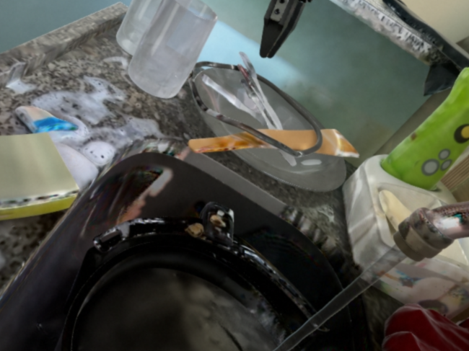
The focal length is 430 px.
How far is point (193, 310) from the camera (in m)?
0.410
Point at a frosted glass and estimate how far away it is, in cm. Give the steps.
Position in the image: (155, 50)
Edge pixels: (144, 31), (198, 58)
Size in the image = sqrt((198 - 144)**2 + (58 - 31)**2) = 60 px
Physical size ~ 7.0 cm
Depth = focal length * physical size / size in the image = 430 * 7.0 / 60 = 50.2 cm
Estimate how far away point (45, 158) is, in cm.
32.1
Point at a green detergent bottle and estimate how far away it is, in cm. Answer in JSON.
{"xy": [468, 112], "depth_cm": 50.6}
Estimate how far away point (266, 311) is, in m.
0.436
